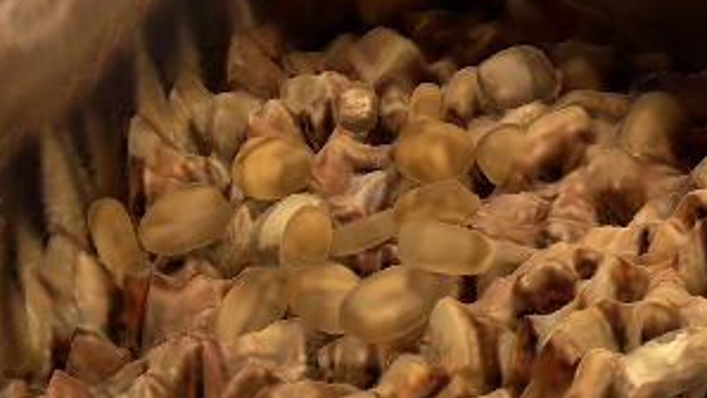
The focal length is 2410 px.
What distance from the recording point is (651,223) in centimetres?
78.4

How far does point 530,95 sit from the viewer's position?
34.35 inches

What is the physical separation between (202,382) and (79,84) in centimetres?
11.9

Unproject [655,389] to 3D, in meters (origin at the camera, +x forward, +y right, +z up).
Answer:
(0.706, 0.089, -0.056)

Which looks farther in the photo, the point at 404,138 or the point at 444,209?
the point at 404,138

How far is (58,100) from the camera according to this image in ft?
2.864

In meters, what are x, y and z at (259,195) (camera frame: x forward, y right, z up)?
(0.893, -0.035, 0.001)

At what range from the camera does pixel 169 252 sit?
89.1 centimetres

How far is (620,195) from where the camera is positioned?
830 millimetres

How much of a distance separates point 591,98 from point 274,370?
151 mm

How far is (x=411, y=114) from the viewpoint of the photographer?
88.6 centimetres

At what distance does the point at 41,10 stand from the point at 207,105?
0.342 feet

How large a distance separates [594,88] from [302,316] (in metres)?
0.141

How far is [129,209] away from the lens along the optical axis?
92.9 centimetres

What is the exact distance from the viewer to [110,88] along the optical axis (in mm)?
895

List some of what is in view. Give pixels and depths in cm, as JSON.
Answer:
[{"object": "brown oval food chunk", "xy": [117, 252], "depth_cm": 90.2}]
